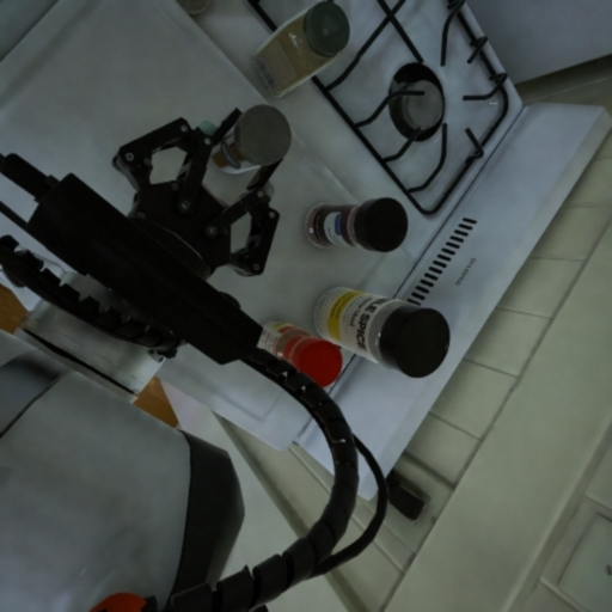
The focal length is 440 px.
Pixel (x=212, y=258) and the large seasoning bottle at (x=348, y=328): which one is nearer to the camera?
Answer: pixel (x=212, y=258)
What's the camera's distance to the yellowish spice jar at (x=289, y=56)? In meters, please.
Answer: 0.413
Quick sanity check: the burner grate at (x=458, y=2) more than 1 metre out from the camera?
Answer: no
